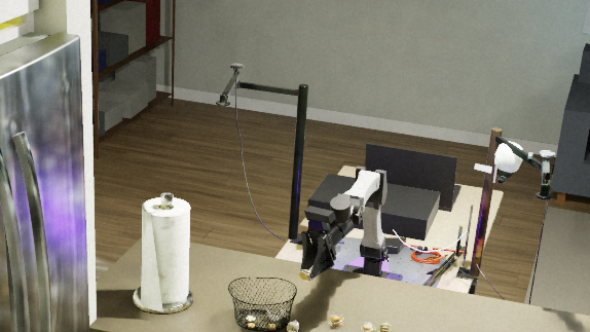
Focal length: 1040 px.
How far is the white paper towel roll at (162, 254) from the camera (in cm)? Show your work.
Real size ~ 13.8 cm
Edge pixels: (141, 254), (188, 255)
Size in the image = sqrt((188 - 141)**2 + (255 - 254)**2) = 47 px
Distance = focal length * real size / size in the image = 1040 * 13.8 / 47 = 305.4 cm
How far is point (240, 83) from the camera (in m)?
3.674
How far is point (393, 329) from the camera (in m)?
3.047
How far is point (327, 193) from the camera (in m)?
4.040
